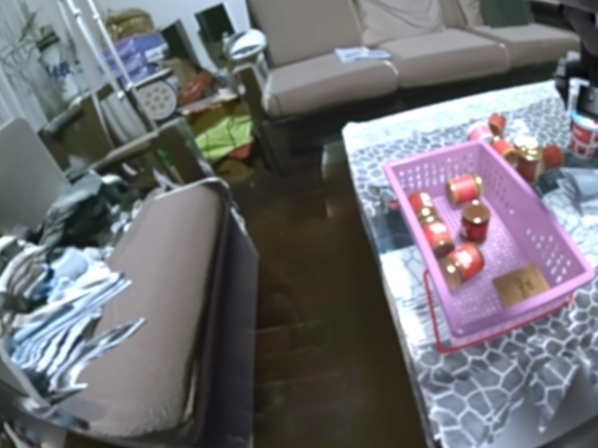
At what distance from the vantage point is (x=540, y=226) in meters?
0.344

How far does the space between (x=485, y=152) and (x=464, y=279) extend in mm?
245

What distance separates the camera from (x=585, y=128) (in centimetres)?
36.4

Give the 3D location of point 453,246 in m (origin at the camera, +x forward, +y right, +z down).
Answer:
(0.426, 0.236, 0.036)

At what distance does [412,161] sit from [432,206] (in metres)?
0.088

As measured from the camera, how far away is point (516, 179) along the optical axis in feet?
1.278

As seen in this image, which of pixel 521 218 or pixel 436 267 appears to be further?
pixel 521 218

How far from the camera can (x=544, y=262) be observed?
342mm

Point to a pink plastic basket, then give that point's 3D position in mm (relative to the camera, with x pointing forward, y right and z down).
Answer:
(470, 334), at (273, 180, 117)

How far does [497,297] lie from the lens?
0.371 metres

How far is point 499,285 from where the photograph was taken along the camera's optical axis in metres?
0.356

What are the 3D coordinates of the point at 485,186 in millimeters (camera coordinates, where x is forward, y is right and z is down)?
(501, 352, -66)

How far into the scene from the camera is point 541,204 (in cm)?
34.0

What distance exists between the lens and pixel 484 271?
409 millimetres

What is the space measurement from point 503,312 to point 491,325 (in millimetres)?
19

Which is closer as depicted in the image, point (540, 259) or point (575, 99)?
point (540, 259)

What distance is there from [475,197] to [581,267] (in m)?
0.254

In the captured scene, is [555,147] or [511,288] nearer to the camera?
[511,288]

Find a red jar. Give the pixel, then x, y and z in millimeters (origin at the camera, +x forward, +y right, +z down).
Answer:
[418,205], at (489, 202, -30)
